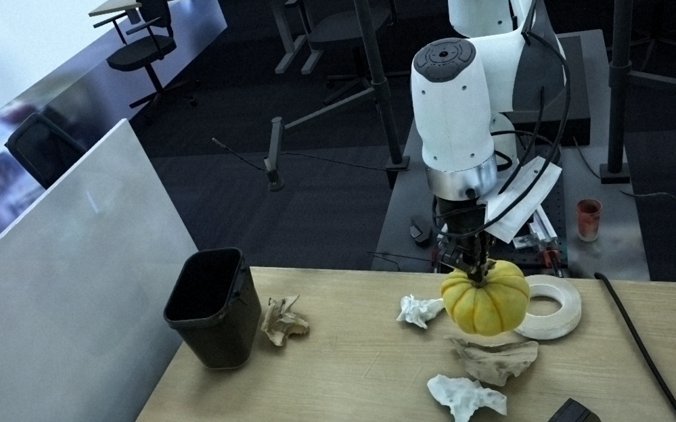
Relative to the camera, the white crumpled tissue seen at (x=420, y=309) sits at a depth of one hundred five centimetres.
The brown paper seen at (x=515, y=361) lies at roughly ninety-three centimetres from the camera.
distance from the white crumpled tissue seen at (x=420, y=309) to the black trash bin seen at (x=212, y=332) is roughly thirty-eight centimetres
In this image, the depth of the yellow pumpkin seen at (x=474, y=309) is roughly eighty-one centimetres.
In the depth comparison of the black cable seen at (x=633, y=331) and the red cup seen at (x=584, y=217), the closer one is the black cable.
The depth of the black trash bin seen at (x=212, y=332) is one hundred two centimetres.
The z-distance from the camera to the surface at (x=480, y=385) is ninety-two centimetres.
